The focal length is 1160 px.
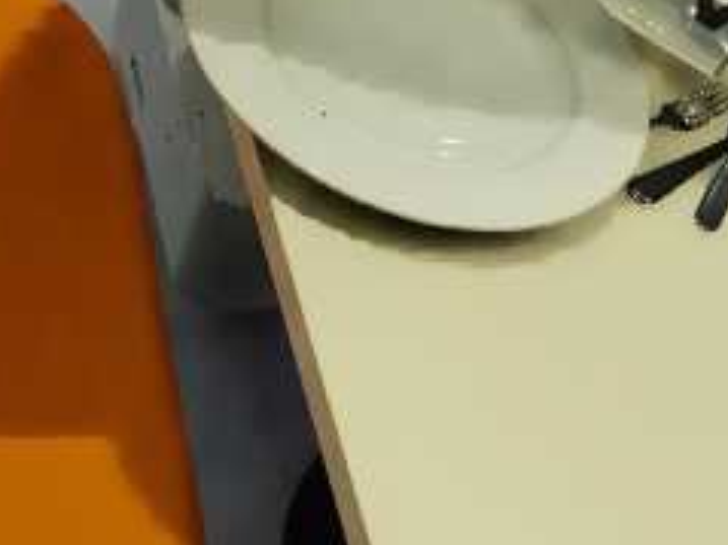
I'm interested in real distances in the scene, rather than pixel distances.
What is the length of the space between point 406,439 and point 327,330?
2.50 inches

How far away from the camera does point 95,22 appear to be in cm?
169.6

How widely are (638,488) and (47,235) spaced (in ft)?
1.613

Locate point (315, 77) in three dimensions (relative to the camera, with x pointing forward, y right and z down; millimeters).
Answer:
(626, -25, -104)

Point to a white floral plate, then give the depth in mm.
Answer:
(434, 101), 640 mm

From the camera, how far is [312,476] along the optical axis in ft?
4.480

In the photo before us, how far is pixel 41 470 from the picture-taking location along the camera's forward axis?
2.494ft

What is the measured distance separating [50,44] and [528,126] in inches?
17.76

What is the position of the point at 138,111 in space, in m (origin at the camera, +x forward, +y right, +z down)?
(1.504, -0.271, -0.202)

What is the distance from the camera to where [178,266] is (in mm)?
1375

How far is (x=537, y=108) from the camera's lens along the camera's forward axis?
66.3 centimetres

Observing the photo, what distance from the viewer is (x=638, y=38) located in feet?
2.458

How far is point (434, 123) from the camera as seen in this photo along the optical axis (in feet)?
2.068

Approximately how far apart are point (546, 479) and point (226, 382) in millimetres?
920

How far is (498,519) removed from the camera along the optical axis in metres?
0.511
